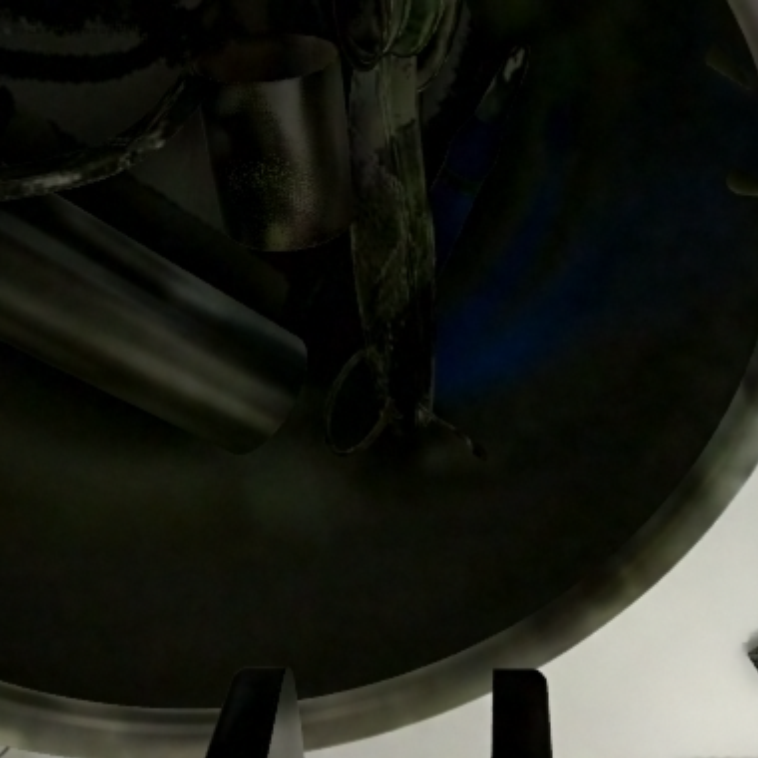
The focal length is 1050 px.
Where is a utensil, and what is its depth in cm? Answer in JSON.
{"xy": [403, 348], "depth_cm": 23.8}
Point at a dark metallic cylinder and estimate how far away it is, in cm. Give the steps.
Location: (108, 298)
Edge pixels: (93, 386), (159, 255)
Span in pixels = √((159 − 93)² + (386 − 255)²) = 147 px
True span ≈ 3.2 cm
Depth = focal length × true span ÷ span in pixels = 1050 × 3.2 ÷ 147 = 22.9 cm
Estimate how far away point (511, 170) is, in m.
0.261
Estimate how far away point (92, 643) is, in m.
0.201
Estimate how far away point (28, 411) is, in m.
0.236
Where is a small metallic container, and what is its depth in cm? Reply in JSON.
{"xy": [264, 190], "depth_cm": 21.5}
